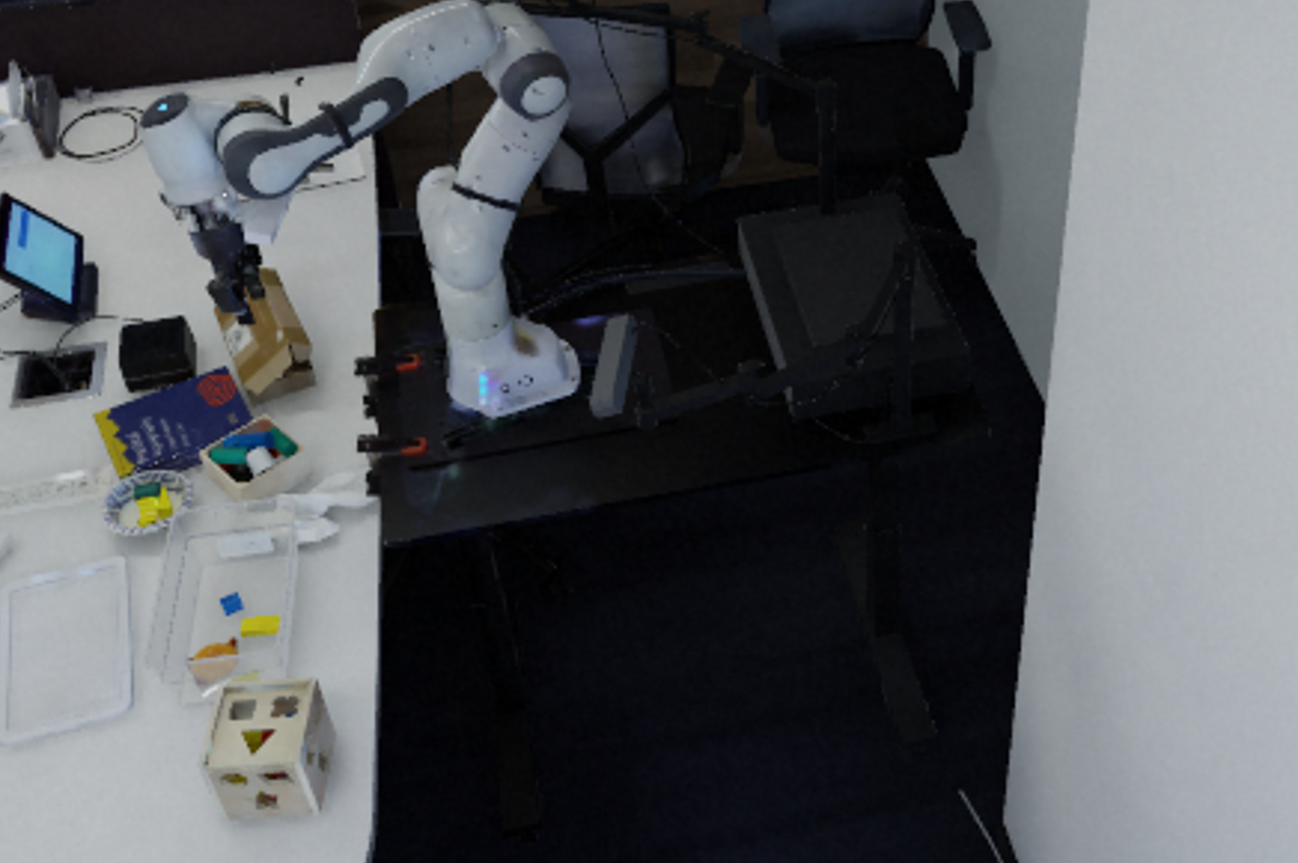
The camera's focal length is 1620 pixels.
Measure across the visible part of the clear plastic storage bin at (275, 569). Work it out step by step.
Physical size ≈ 20.9 cm
Opposite edges: (155, 592), (293, 607)
Apparent size = √((293 - 155)² + (607 - 592)²) = 139 px
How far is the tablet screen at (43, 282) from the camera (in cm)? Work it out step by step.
Physical size ≈ 21.6 cm
Opposite edges: (40, 320), (49, 217)
Apparent size = √((49 - 40)² + (320 - 217)²) = 103 px
Distance from the camera = focal length · physical size / apparent size = 1620 · 21.6 / 103 = 339.7 cm
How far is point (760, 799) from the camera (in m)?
3.255
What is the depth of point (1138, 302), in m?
1.968
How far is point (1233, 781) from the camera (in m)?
1.912
